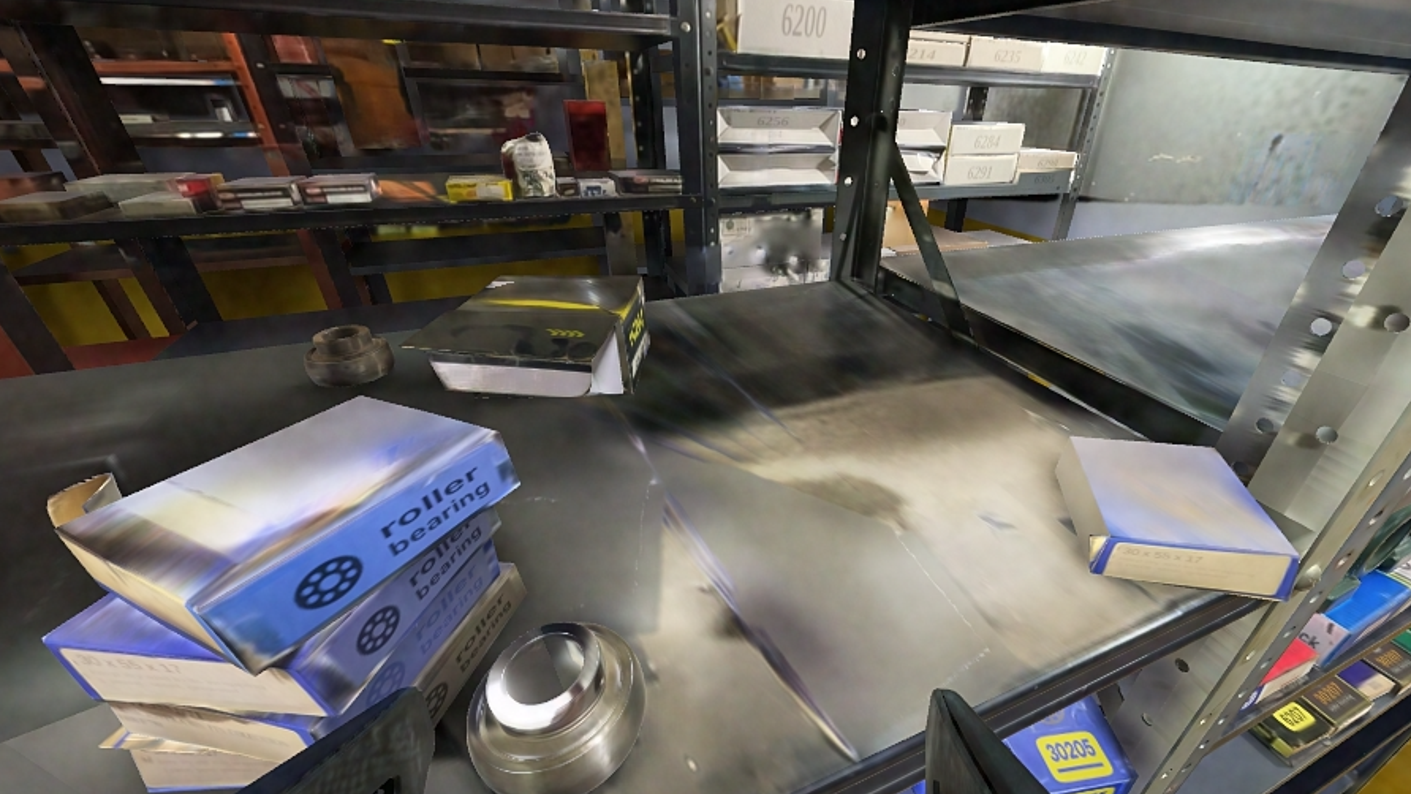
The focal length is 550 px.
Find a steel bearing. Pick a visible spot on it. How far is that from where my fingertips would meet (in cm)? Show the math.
Where the fingertips would meet: pixel (671, 723), depth ≈ 9.1 cm
Steel bearing: pixel (535, 714), depth ≈ 13.9 cm
Ahead = object depth − fingertip depth = 13.9 − 9.1 = 4.8 cm
Right of the fingertips ≈ -4.3 cm
Down from the fingertips ≈ 2.7 cm
Total distance = √(ahead² + right² + down²) = √(4.8² + (-4.3)² + 2.7²) = 7.0 cm
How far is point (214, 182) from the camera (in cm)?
76.9
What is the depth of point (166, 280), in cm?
105.2
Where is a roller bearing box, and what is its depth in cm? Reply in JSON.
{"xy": [211, 567], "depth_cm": 11.3}
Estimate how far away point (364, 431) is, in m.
0.161
